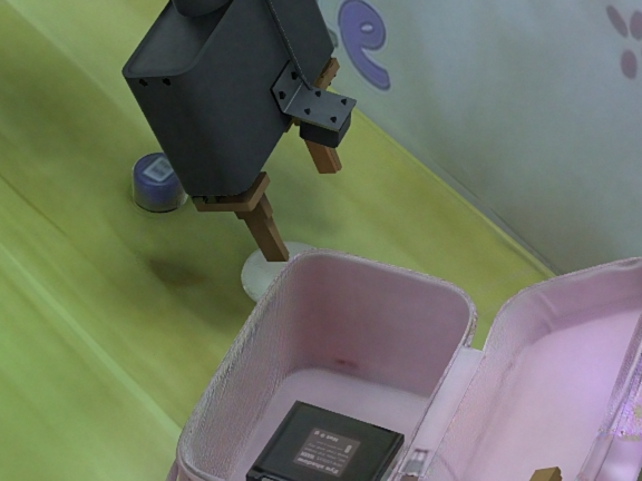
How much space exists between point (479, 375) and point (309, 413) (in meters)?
0.113

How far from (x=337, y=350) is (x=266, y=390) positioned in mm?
50

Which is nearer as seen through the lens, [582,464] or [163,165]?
[582,464]

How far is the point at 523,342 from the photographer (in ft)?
4.826

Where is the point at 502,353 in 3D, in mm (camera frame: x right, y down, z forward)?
(100, 62, 1454)

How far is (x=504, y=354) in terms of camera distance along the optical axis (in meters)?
1.456

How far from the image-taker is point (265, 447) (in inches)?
58.03

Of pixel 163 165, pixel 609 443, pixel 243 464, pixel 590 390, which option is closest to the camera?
pixel 609 443

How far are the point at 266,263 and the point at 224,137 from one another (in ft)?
0.570

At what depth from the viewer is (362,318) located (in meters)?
1.515

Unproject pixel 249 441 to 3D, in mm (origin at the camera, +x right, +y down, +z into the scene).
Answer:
(-41, 115, 1508)

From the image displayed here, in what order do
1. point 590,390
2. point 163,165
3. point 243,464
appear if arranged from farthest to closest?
point 163,165, point 243,464, point 590,390

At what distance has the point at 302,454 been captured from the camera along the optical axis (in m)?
1.469

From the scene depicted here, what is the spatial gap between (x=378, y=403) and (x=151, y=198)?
0.699 feet

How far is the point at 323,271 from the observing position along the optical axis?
4.934 feet

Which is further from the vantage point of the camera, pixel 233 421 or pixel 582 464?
pixel 233 421

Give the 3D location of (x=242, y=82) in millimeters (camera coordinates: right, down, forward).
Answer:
(-44, -87, 1462)

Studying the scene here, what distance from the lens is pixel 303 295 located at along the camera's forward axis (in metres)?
1.514

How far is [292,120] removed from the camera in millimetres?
1519

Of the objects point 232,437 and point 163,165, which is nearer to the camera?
point 232,437

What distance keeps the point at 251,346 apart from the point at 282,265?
144mm

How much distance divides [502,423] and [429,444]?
56mm

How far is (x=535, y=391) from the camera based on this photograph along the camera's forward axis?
4.704 feet
